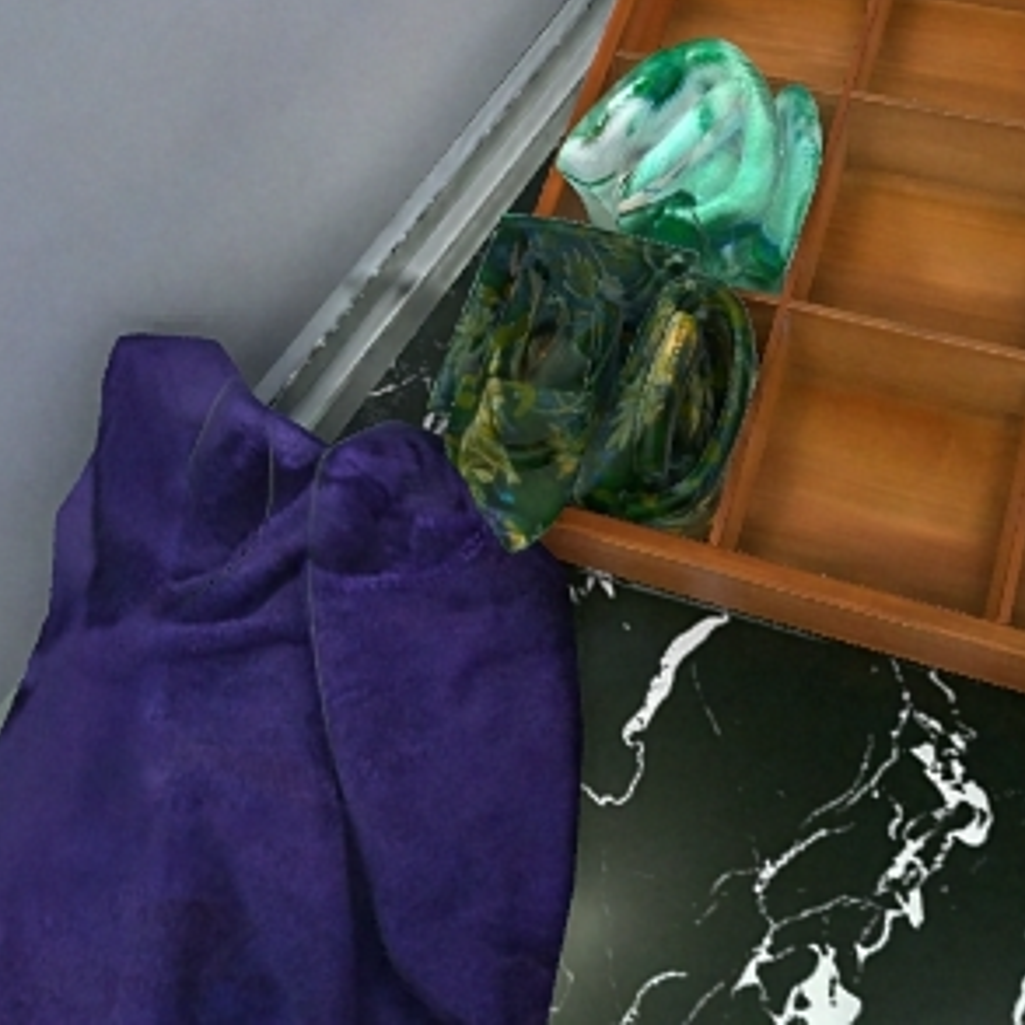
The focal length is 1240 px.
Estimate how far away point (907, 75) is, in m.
0.475
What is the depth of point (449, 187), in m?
0.523
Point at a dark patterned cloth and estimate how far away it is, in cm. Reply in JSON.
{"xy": [533, 407], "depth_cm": 36.8}
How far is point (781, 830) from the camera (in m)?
0.376
